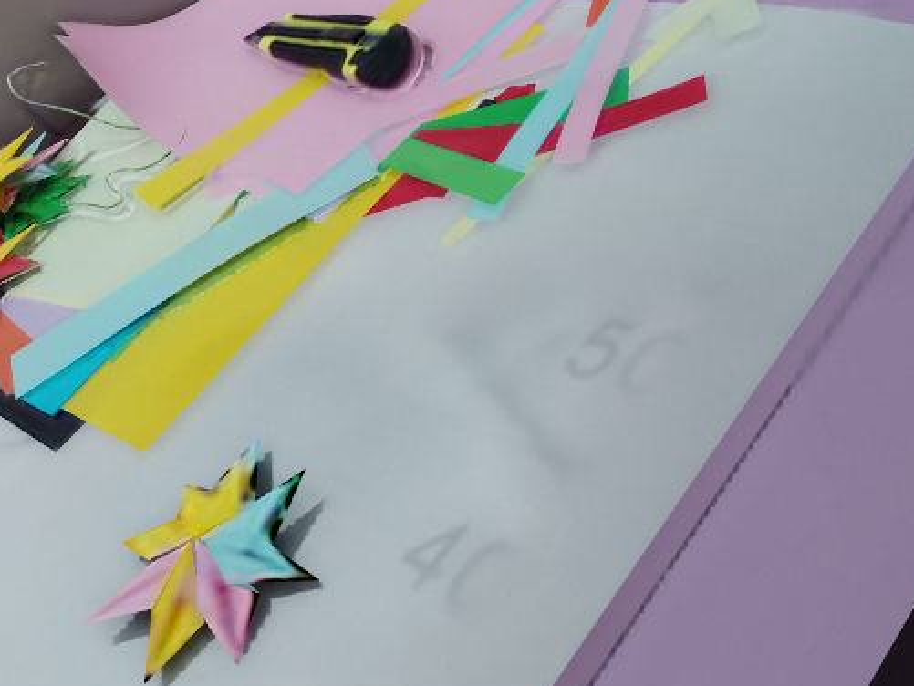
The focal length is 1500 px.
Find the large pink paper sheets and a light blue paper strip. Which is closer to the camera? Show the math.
Large pink paper sheets: at (172, 79), depth ≈ 92.7 cm
Light blue paper strip: at (230, 238), depth ≈ 74.4 cm
Depths: 74.4 < 92.7
Closer to the camera: light blue paper strip
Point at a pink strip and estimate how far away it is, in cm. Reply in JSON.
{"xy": [593, 79], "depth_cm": 69.0}
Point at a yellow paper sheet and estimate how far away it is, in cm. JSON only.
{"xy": [174, 354], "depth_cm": 70.3}
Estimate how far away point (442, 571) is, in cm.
51.5
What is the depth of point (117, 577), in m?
0.61
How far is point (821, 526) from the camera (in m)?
0.45
